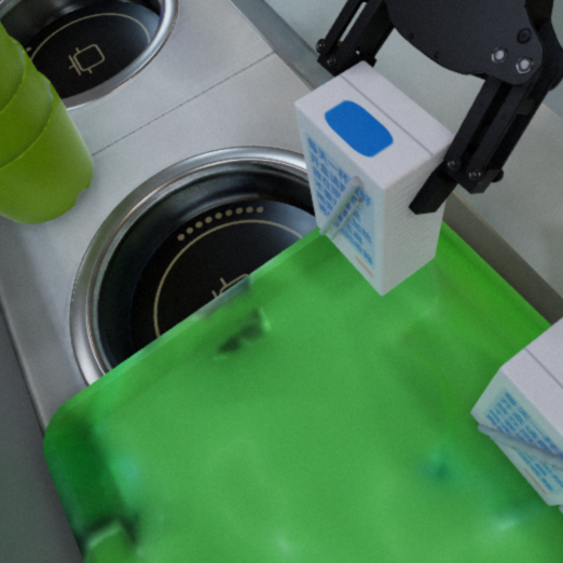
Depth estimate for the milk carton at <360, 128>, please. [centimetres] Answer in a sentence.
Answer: It's roughly 21.4 cm from the lens.
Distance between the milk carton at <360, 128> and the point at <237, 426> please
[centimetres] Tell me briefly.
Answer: Somewhere around 20.7 cm.
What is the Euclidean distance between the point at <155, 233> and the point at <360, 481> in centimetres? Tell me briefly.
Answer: Straight line: 26.1 cm.
